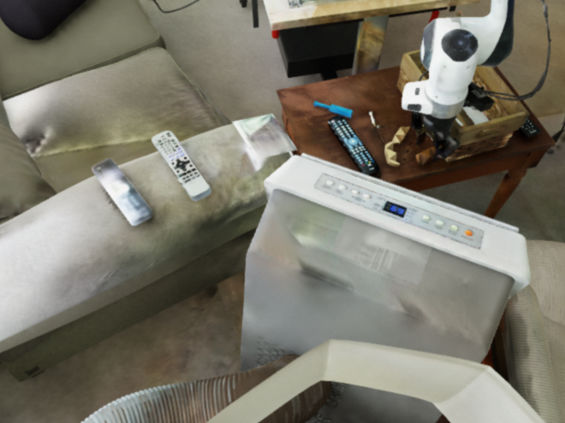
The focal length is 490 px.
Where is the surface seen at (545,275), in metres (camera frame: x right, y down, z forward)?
(0.639, 0.156, 1.207)

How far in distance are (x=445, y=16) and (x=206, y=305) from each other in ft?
6.15

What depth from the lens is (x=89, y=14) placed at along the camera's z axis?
178.4cm

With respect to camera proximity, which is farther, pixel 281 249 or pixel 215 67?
pixel 215 67

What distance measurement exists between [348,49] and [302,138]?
0.91 m

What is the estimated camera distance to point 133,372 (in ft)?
5.12

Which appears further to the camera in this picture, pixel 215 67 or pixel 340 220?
pixel 215 67

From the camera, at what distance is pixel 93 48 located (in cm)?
170.1

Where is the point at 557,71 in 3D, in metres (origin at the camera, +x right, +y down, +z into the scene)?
(1.266, -0.646, 2.276)

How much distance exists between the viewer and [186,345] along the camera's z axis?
160.5 centimetres

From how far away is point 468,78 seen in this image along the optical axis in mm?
974

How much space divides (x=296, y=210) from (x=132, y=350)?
0.96 m

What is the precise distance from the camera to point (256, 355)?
1137 millimetres

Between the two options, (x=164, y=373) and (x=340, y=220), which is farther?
(x=164, y=373)

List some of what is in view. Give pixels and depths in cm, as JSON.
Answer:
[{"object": "glossy remote", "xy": [104, 174], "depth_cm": 106.3}, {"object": "dark bolster pillow", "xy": [31, 2], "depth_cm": 159.8}, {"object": "long remote", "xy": [337, 126], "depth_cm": 130.4}, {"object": "flat plastic sheet", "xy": [271, 140], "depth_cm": 115.0}]

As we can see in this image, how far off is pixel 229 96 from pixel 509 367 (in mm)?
1596

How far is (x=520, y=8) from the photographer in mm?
2517

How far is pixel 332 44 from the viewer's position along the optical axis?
2.07 m
